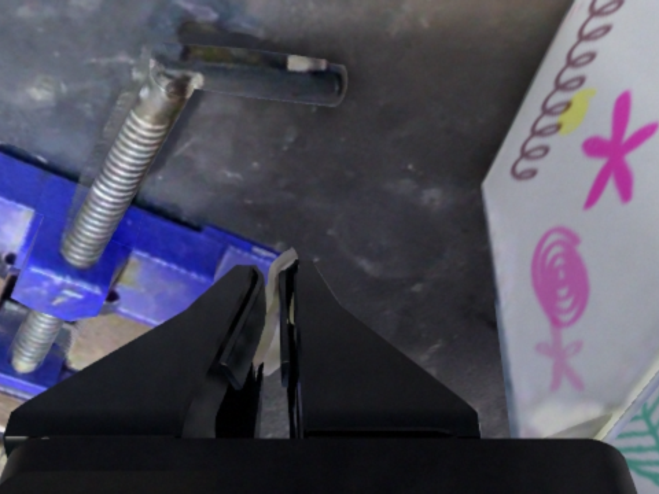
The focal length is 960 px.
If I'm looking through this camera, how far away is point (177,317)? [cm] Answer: Around 14.7cm.
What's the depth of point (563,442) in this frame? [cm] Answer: Around 10.6cm.
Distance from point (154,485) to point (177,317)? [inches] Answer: Around 1.8in.
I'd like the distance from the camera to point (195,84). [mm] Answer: Around 285mm.
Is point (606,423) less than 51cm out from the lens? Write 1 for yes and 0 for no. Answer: 1
